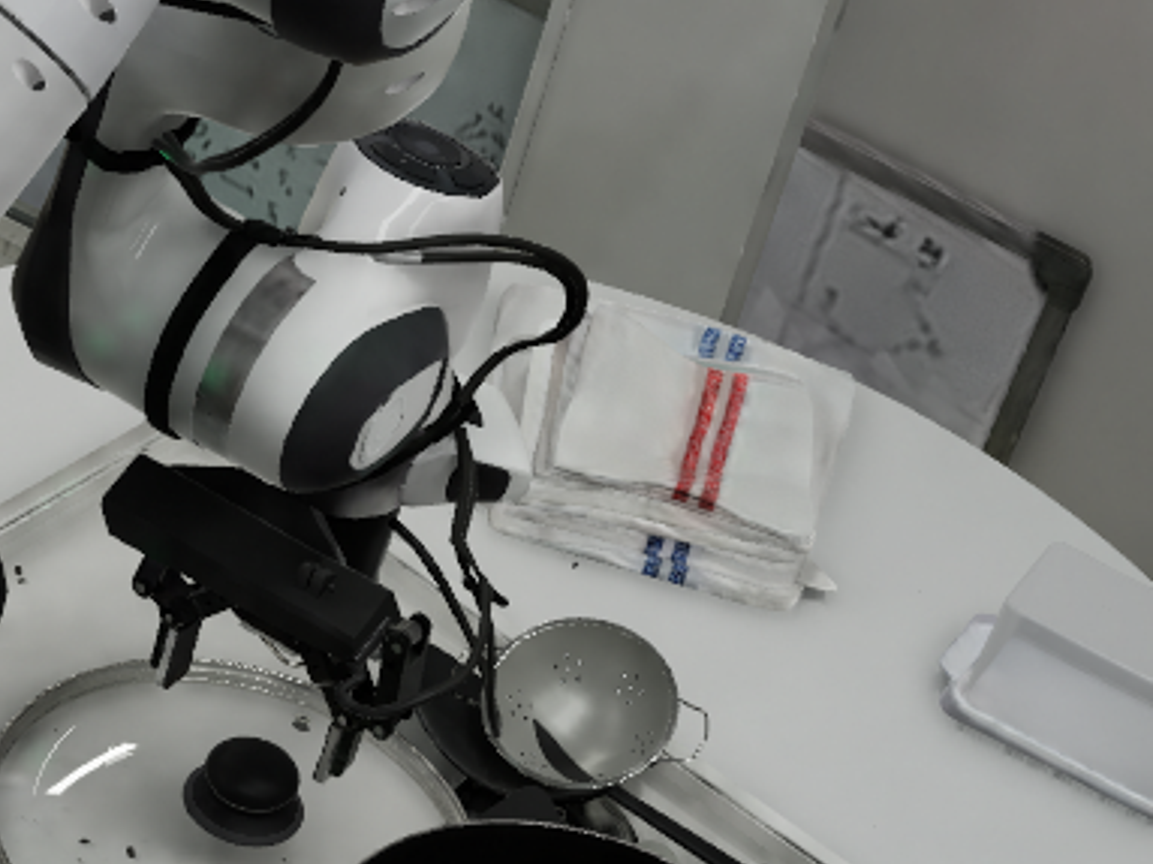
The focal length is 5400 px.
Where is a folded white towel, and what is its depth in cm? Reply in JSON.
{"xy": [769, 591], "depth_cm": 285.7}
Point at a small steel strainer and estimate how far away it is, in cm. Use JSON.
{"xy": [606, 751], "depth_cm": 271.2}
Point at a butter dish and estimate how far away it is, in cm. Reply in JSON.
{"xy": [1003, 733], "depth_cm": 280.6}
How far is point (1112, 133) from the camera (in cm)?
339.7
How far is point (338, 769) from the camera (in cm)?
253.5
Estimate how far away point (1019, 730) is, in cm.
279.9
